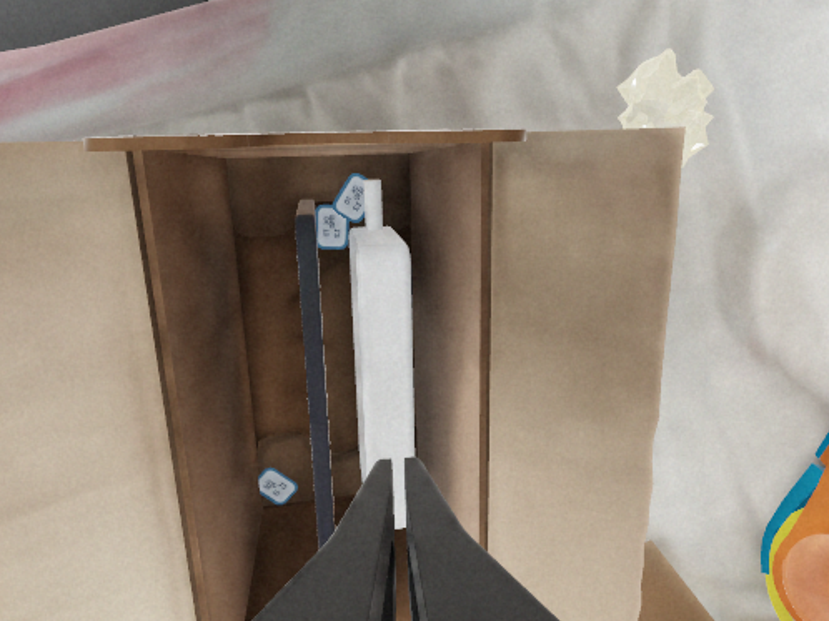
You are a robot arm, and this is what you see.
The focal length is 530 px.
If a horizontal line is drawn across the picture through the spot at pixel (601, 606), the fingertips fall above it.
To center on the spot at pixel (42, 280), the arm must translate left.
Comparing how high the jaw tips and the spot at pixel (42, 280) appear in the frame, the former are lower.
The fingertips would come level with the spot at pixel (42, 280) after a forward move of 4.1 centimetres.
